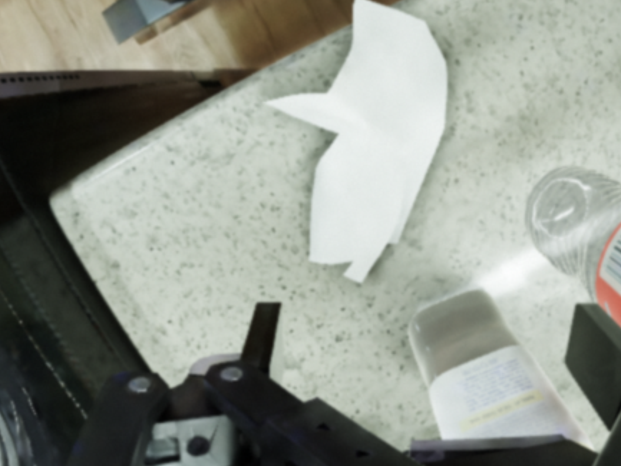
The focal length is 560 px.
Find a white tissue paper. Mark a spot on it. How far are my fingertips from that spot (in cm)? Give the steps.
Where the fingertips would meet: pixel (425, 315), depth: about 16.8 cm
White tissue paper: pixel (402, 111), depth: about 29.7 cm
Ahead = object depth - fingertip depth = 29.7 - 16.8 = 12.9 cm
Right of the fingertips: about 1.6 cm
Down from the fingertips: about -8.8 cm
Distance = sqrt(ahead^2 + right^2 + down^2) = sqrt(12.9^2 + 1.6^2 + (-8.8)^2) = 15.7 cm
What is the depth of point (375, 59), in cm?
28.8
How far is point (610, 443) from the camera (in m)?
0.078
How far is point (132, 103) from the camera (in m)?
0.561
